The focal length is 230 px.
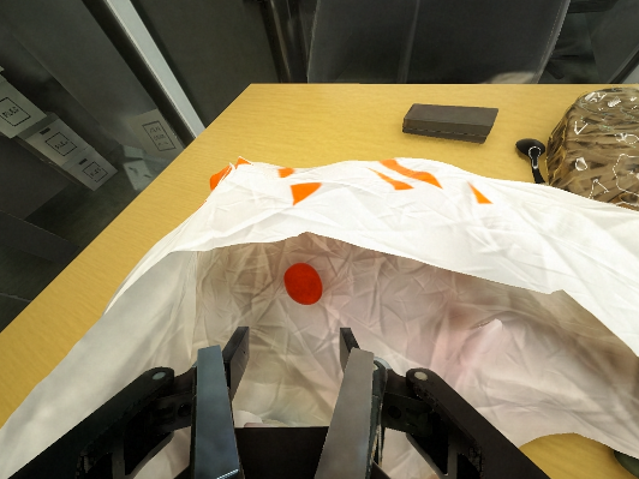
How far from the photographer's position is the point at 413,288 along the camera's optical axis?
0.266 metres

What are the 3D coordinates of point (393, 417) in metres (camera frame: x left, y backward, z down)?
(-0.029, -0.099, 0.072)

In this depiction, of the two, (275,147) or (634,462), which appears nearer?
(634,462)

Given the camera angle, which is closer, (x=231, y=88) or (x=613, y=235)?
(x=613, y=235)

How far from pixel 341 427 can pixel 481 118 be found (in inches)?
17.54

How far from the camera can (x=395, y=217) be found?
14.5 centimetres

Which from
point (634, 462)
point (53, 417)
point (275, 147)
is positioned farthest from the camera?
point (275, 147)

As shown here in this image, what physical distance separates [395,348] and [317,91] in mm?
566

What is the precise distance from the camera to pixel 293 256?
0.998 ft

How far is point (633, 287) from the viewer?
0.126 m

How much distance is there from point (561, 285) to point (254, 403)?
24.2 cm

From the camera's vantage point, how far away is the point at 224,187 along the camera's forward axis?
0.154m

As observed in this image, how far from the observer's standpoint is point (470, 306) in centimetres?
23.9

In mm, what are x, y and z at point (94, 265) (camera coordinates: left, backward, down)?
(373, -346, 43)

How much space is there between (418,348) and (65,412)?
25.0cm

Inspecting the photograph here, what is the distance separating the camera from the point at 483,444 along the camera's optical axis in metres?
0.072

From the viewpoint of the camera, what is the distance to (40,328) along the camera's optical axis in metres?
0.299
